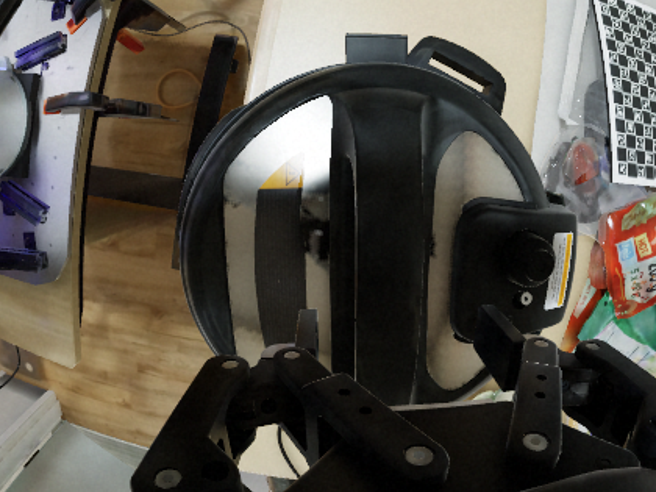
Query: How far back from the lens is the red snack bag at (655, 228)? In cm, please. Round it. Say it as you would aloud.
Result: forty-three centimetres
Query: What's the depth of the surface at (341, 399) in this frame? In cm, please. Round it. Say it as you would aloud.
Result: nine centimetres
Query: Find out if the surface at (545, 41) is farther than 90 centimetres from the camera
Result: no
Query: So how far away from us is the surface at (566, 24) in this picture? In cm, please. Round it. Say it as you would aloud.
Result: forty-two centimetres
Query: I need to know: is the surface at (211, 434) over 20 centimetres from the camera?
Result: no
